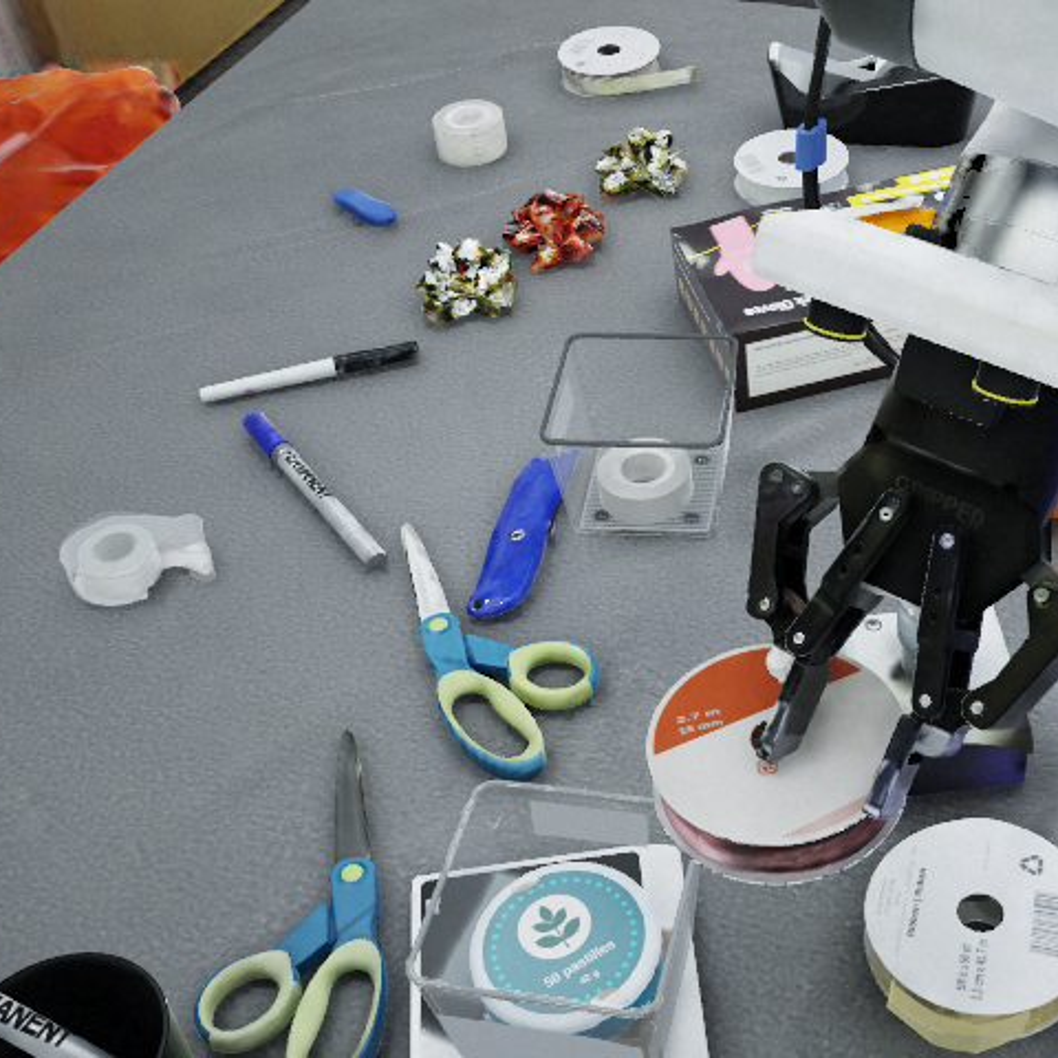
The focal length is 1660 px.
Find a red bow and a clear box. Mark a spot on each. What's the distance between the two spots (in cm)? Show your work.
Red bow: at (554, 232), depth ≈ 115.6 cm
Clear box: at (682, 477), depth ≈ 89.5 cm
Gap across the image ≈ 20.1 cm
Depth gap = 115.6 − 89.5 = 26.1 cm
Distance = √(gap across the image² + depth gap²) = √(20.1² + 26.1²) = 32.9 cm
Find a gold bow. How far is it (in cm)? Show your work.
Location: (457, 278)
Edge pixels: (414, 288), (509, 272)
Size in pixels = √((509 − 414)² + (288 − 272)²) = 96 px
Actual size ≈ 6.4 cm
Distance = focal length × actual size ÷ size in pixels = 1660 × 6.4 ÷ 96 = 110.7 cm
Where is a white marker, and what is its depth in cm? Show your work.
Location: (325, 366)
Edge pixels: (200, 396), (334, 366)
Size in pixels = √((334 − 200)² + (396 − 366)²) = 137 px
Actual size ≈ 8.5 cm
Distance = focal length × actual size ÷ size in pixels = 1660 × 8.5 ÷ 137 = 103.0 cm
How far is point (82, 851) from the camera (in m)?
0.800
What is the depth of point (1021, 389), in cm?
50.8
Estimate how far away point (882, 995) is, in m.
0.718
